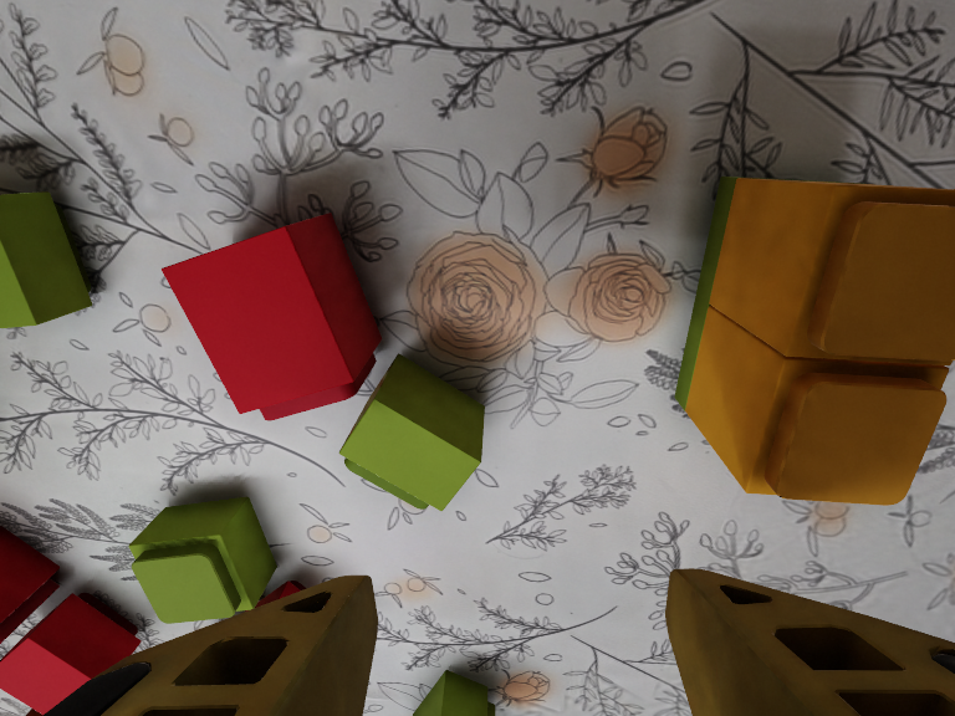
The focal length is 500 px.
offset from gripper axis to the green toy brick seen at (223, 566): left 9.0 centimeters / down 4.6 centimeters
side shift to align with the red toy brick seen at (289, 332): left 5.3 centimeters
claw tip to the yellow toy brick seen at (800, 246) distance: 8.3 centimeters
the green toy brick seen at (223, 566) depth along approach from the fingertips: 5.2 centimeters
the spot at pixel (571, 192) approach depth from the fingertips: 7.1 centimeters
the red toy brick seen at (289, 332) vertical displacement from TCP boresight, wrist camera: up 3.6 centimeters
